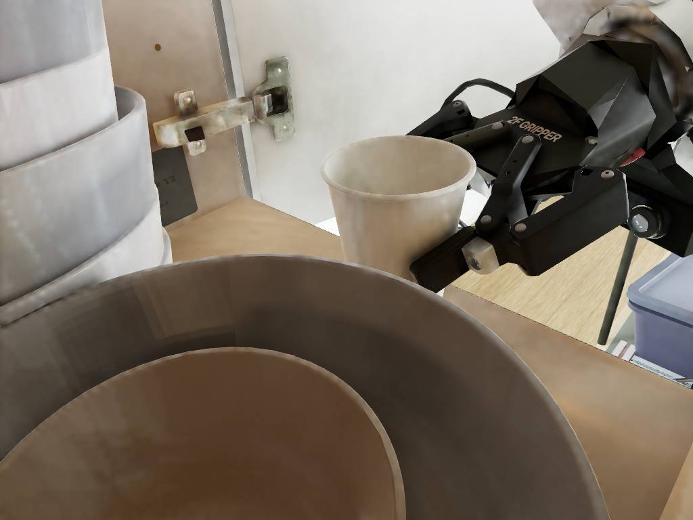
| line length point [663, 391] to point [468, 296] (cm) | 11 |
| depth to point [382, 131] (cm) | 51 |
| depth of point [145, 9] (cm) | 35 |
